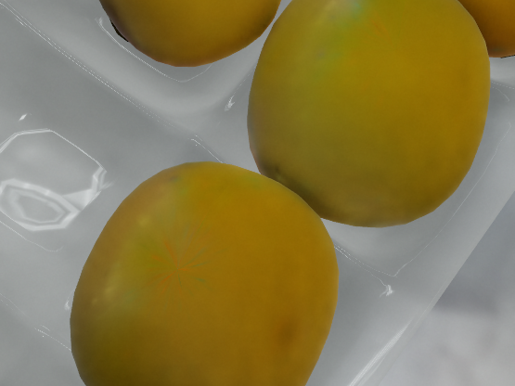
the surface at <266, 149>/the persimmon at pixel <160, 340> closer to jaws: persimmon at pixel <160, 340>
approach-axis distance from the jaw tips to the surface at <156, 275> (m): 0.03
fingertips to the surface at <322, 286> along approach axis (m): 0.04
Vertical TCP aim correction toward the surface at <156, 275> (wrist cam): down
Image-frame vertical shift to point the jaws at the surface at <322, 286>: down
